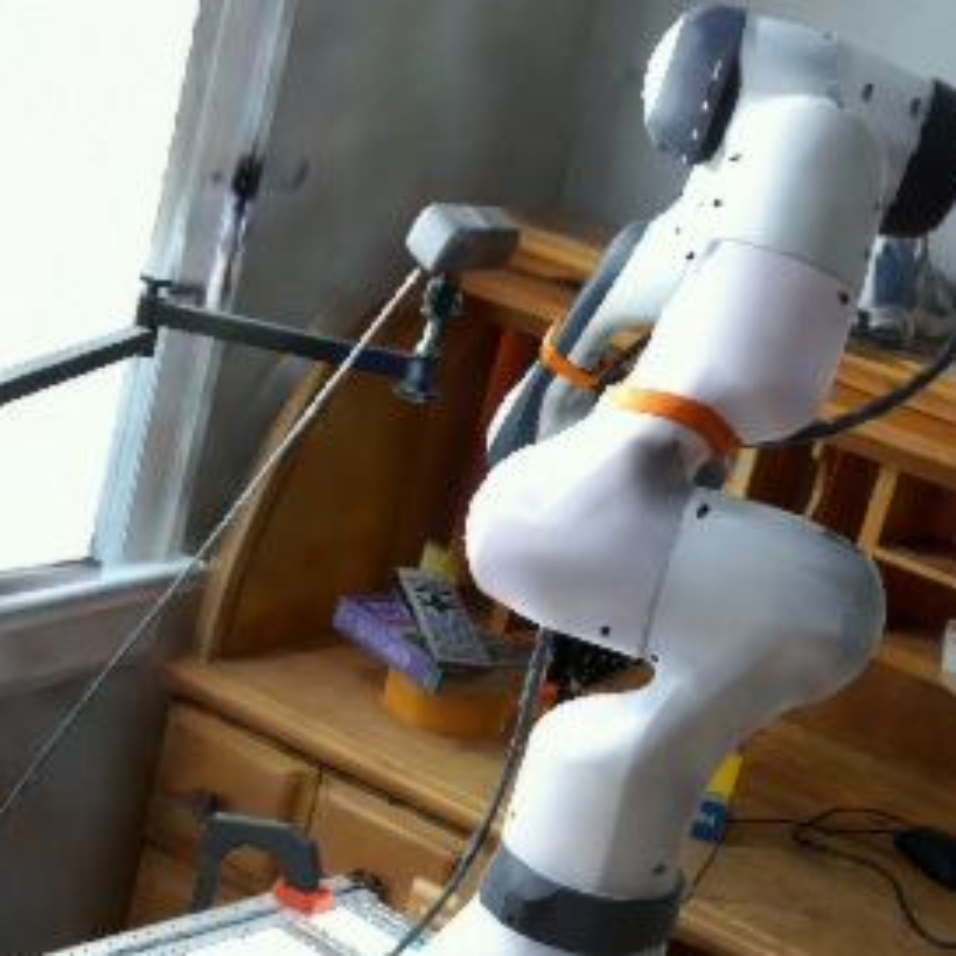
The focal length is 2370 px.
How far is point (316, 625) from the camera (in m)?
2.31
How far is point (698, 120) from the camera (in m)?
1.48
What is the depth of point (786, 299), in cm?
138.5
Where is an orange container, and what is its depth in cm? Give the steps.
Location: (414, 709)
Edge pixels: (381, 693), (503, 722)
Span in pixels = sqrt((503 - 381)^2 + (722 - 693)^2) = 125 px
Actual span ≈ 11.5 cm
Depth = focal length * actual span / span in pixels = 2370 * 11.5 / 125 = 218.0 cm
